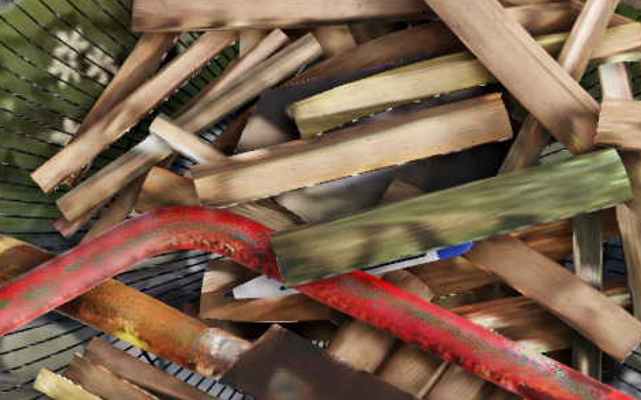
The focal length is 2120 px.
<question>Work out how far the light brown stick at (174, 68) is from the camera's viewpoint. Reply in plain English.</question>
<answer>In this image, the depth of the light brown stick at (174, 68) is roughly 119.1cm.</answer>
<question>How far is the point at (531, 42) from where the picture was taken? Reply in plain English.</question>
<answer>The point at (531, 42) has a depth from the camera of 114.6cm.</answer>
<question>is the camera less than 90cm away from the point at (36, 154)</question>
<answer>No.</answer>
<question>how far away is the point at (336, 150) from the camera in this shot
Reply in plain English.</question>
<answer>The depth at the point at (336, 150) is 113.3cm.</answer>
<question>What's the camera depth reading for the point at (434, 329)? Reply in plain English.</question>
<answer>The point at (434, 329) is at a depth of 107.5cm.</answer>
<question>What is the depth value of the point at (267, 263)? Reply in plain English.</question>
<answer>The depth of the point at (267, 263) is 109.7cm.</answer>
<question>depth from camera for the point at (417, 302)
Reply in plain English.</question>
<answer>In camera coordinates, the point at (417, 302) has a depth of 108.3cm.</answer>
